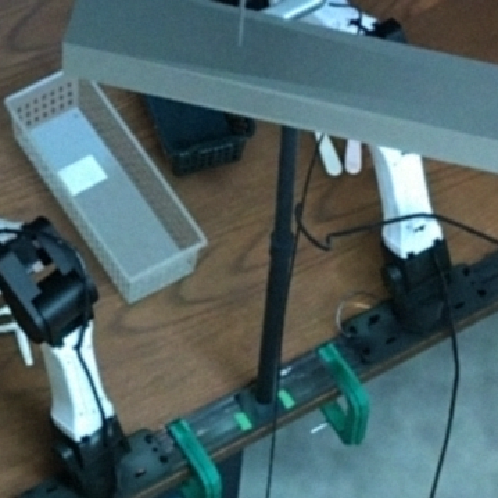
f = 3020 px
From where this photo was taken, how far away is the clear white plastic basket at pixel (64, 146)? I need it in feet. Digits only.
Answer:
14
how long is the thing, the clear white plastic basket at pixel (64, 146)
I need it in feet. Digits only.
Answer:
1
